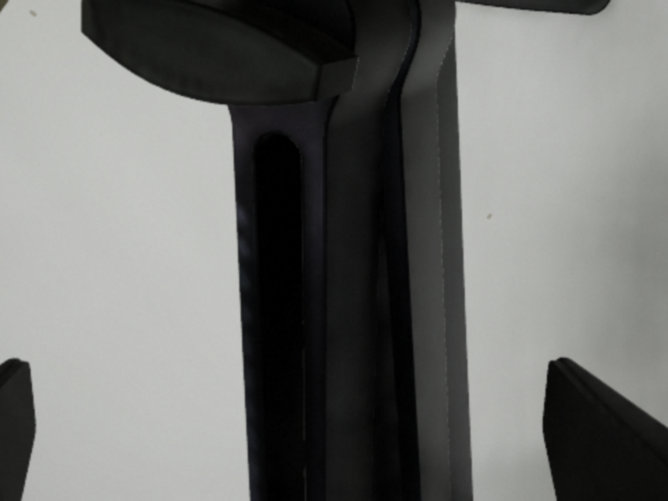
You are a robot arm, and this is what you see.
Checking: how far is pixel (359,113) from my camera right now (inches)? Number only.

4.5

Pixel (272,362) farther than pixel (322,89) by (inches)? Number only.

1.9

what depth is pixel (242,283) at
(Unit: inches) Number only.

4.7

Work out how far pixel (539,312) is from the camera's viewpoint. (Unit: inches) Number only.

14.1

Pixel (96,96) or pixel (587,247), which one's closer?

pixel (587,247)

